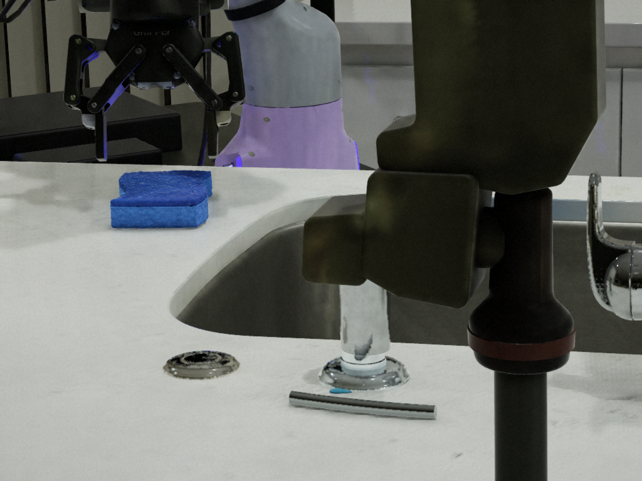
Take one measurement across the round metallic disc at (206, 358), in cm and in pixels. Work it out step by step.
Real size ≈ 2.3 cm
Edge pixels: (183, 358), (220, 358)
Size in the image = 220 − 183 = 37 px
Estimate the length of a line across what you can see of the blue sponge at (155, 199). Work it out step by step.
Real size ≈ 7.7 cm
Edge pixels: (112, 199), (207, 199)
Size in the image = 207 − 112 = 95 px
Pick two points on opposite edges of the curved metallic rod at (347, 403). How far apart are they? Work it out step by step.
Real size ≈ 8.7 cm
Edge pixels: (289, 398), (436, 413)
Size in the image = √((436 − 289)² + (413 − 398)²) = 148 px
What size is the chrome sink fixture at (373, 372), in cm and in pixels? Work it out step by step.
Real size ≈ 5.2 cm
Edge pixels: (321, 369), (409, 375)
Size in the image = √((409 − 321)² + (375 − 369)²) = 88 px
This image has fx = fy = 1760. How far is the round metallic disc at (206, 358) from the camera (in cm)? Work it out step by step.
Depth = focal length × real size / size in the image = 1760 × 2.3 / 37 = 109.4 cm
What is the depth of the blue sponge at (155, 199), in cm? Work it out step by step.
Depth = focal length × real size / size in the image = 1760 × 7.7 / 95 = 142.7 cm
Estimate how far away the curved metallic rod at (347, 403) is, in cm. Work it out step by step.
Depth = focal length × real size / size in the image = 1760 × 8.7 / 148 = 103.5 cm
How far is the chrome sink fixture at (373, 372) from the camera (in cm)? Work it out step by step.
Depth = focal length × real size / size in the image = 1760 × 5.2 / 88 = 104.0 cm
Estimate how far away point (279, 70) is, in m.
1.886
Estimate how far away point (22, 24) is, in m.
3.358
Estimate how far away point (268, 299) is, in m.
1.463
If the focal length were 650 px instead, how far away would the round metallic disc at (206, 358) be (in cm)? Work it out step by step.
Depth = focal length × real size / size in the image = 650 × 2.3 / 37 = 40.4 cm
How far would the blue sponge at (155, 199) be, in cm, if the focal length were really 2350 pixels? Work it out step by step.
Depth = focal length × real size / size in the image = 2350 × 7.7 / 95 = 190.5 cm
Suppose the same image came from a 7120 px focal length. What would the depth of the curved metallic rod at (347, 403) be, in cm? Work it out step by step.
Depth = focal length × real size / size in the image = 7120 × 8.7 / 148 = 418.5 cm
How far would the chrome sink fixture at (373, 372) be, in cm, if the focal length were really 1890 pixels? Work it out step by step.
Depth = focal length × real size / size in the image = 1890 × 5.2 / 88 = 111.7 cm
